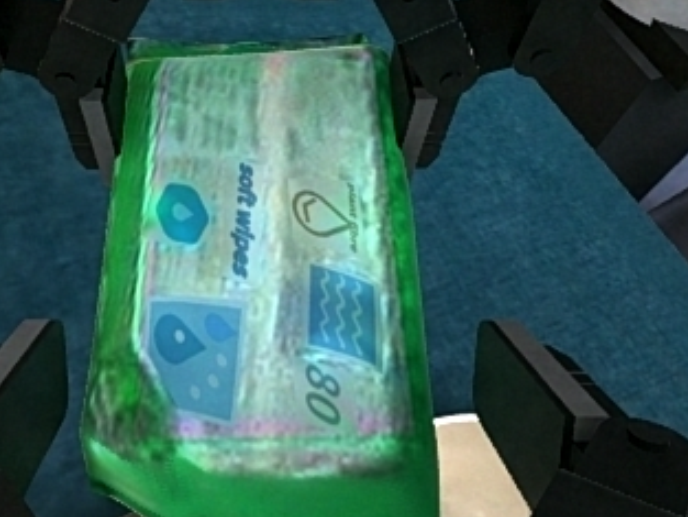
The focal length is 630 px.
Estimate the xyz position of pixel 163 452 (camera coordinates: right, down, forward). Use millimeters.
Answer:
(-38, 39, 130)

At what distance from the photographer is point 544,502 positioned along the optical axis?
0.244 ft

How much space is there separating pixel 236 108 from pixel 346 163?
31 millimetres

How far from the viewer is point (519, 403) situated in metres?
0.12

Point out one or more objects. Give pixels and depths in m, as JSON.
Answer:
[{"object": "green wet wipes packet", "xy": [324, 359], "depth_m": 0.135}]

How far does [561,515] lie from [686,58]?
1.452 ft

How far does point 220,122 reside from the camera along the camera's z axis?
0.15 meters

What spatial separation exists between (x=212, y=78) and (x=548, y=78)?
0.45 meters

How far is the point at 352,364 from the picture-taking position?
0.447 ft

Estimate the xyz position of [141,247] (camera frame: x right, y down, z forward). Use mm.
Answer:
(-47, -3, 142)

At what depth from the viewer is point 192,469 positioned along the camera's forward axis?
0.13 m

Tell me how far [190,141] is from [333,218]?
0.04m

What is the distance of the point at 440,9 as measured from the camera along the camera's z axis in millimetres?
118

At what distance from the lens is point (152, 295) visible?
0.14m

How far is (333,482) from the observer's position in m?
0.13
